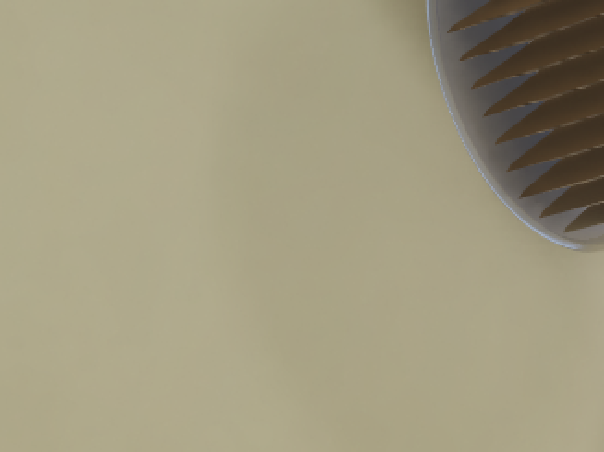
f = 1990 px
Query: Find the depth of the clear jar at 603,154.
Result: 13.6 in
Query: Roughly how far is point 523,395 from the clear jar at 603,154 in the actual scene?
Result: 1.9 in
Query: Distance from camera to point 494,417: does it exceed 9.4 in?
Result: yes
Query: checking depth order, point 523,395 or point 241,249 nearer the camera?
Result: point 241,249
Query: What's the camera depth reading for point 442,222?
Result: 13.9 in
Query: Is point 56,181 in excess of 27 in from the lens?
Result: no
